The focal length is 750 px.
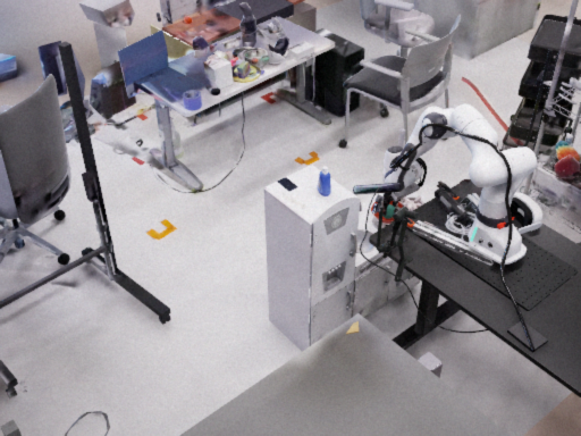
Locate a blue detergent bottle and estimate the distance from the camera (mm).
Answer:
(323, 182), 2982 mm

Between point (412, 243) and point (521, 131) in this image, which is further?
point (521, 131)

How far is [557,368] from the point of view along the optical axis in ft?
8.05

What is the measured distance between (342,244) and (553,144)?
1.95 m

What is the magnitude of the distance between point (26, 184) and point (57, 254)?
61.1cm

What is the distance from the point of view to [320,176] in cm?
298.3

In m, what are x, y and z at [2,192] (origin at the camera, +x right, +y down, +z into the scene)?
(-1.356, -0.120, 3.524)

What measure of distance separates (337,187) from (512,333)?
92.5cm

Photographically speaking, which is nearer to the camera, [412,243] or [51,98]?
[412,243]

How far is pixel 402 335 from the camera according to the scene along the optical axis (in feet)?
11.28

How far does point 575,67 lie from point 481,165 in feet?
6.13

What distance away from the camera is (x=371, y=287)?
11.353 feet

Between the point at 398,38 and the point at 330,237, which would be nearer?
the point at 330,237

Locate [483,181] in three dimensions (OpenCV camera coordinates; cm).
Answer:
(66.6, -12.7, 257.3)

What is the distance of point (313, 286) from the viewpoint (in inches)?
123.03

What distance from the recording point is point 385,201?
3386 millimetres

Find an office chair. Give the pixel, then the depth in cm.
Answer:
(30,164), 329.8 cm

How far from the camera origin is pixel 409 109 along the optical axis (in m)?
4.22

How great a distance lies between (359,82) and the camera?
439.8 centimetres
